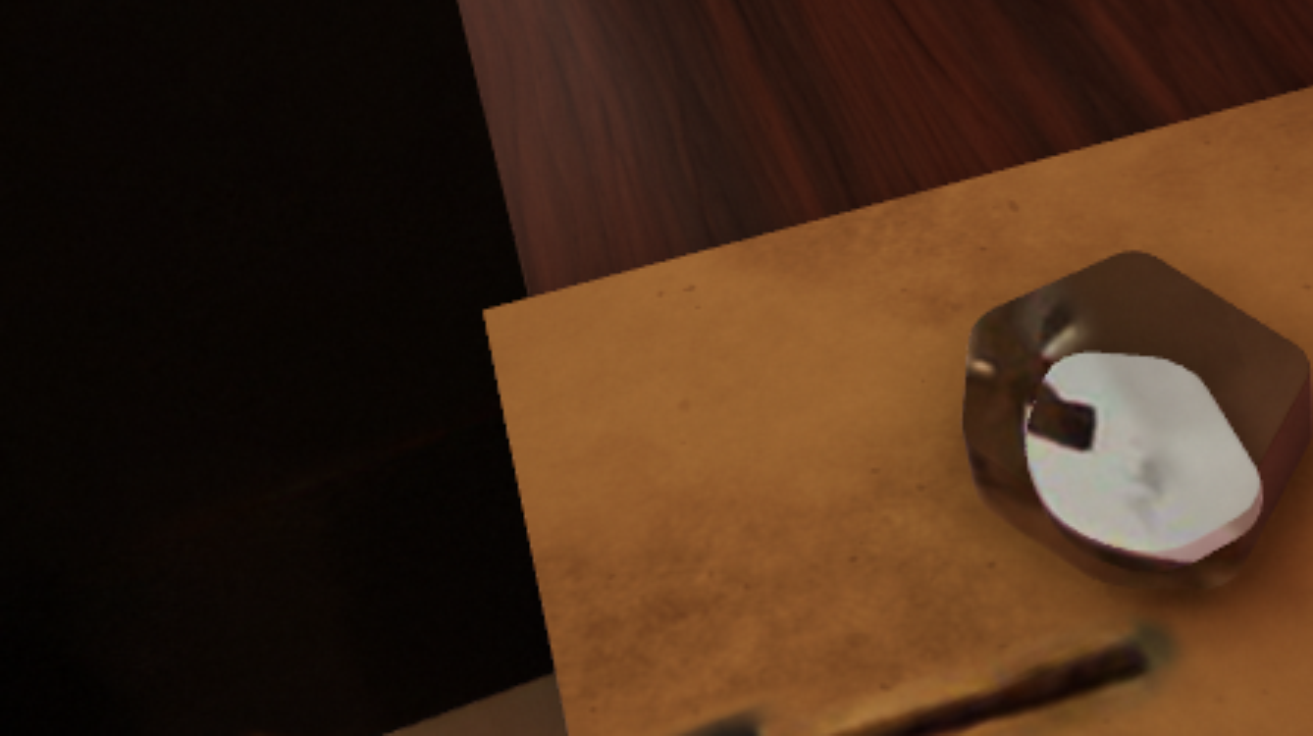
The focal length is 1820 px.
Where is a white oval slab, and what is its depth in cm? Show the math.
Location: (1105, 490)
Edges: (1042, 503), (1221, 413)
Size in the image = √((1221 - 1042)² + (503 - 413)²) = 200 px
Real size ≈ 3.7 cm
Distance = focal length · real size / size in the image = 1820 · 3.7 / 200 = 33.7 cm
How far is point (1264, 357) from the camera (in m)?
0.344
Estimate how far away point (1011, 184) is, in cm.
43.1
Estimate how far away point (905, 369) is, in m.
0.390
